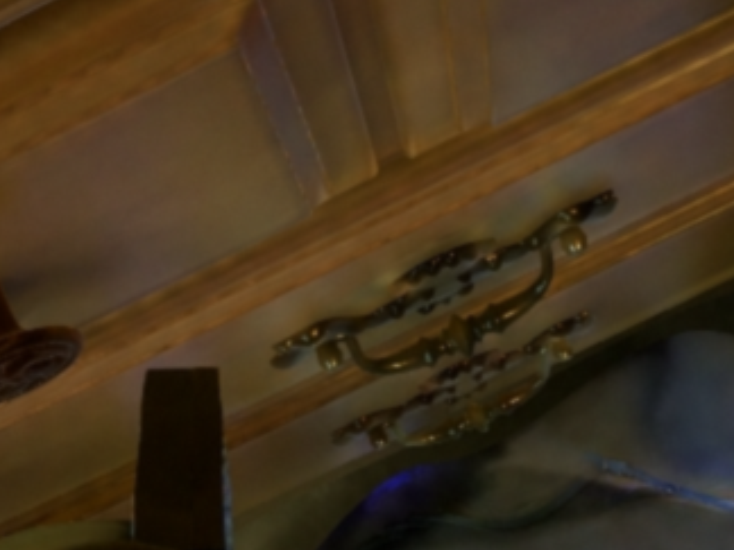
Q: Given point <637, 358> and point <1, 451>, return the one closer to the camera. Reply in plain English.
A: Point <1, 451> is nearer.
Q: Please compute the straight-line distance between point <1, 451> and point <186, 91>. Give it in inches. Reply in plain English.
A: Approximately 7.6 in.
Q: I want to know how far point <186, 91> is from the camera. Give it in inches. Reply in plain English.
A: Close to 12.9 in.
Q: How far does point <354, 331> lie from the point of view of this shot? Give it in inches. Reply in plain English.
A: Somewhere near 20.5 in.
